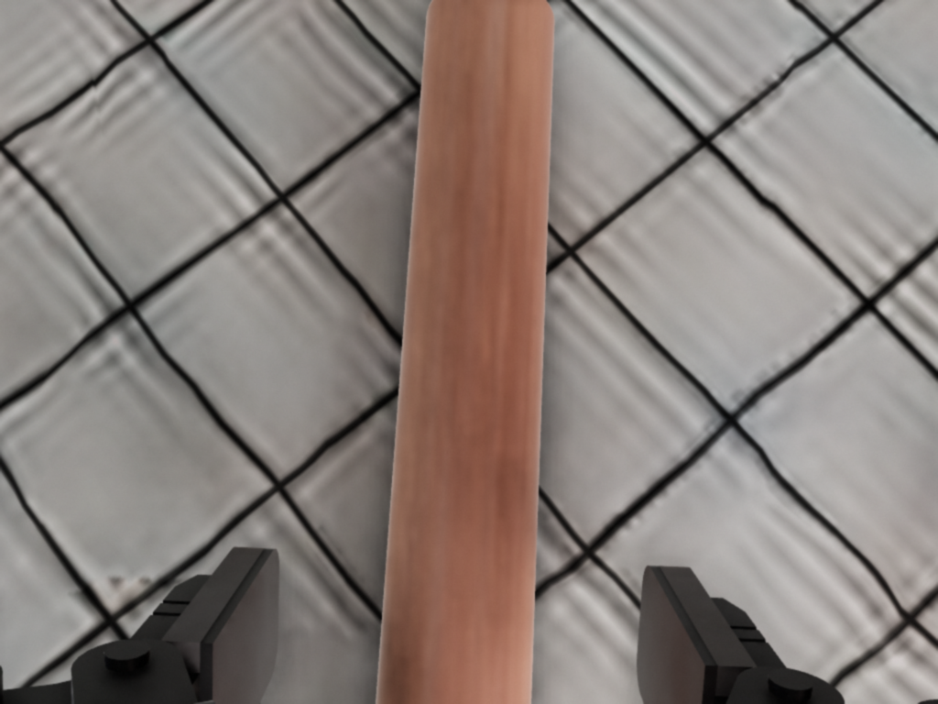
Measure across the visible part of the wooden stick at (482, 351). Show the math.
True size ≈ 2.5 cm
Endpoints: (402, 349), (543, 354)
Apparent size = √((543 - 402)² + (354 - 349)²) = 141 px
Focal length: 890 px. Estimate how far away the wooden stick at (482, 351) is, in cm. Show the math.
Distance = focal length × true size / apparent size = 890 × 2.5 / 141 = 15.8 cm
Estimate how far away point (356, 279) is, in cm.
18.3
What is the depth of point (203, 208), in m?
0.19
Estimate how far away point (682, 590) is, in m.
0.14
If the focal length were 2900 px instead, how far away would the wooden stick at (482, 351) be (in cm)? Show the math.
Distance = focal length × true size / apparent size = 2900 × 2.5 / 141 = 51.4 cm
